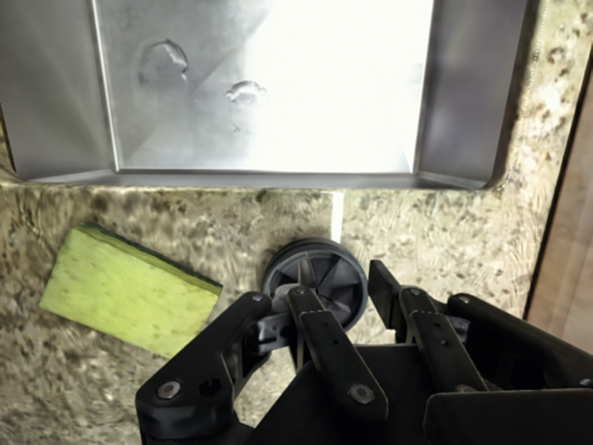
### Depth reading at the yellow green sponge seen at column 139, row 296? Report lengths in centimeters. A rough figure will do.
21

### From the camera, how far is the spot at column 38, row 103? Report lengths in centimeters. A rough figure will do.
24

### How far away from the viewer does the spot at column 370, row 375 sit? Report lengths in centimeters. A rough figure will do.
7

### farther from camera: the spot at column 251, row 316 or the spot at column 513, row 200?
spot at column 513, row 200

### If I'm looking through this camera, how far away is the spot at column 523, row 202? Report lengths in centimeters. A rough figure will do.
23

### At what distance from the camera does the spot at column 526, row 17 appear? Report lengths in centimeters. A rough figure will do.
21

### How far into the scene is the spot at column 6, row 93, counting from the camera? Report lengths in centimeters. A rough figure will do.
21

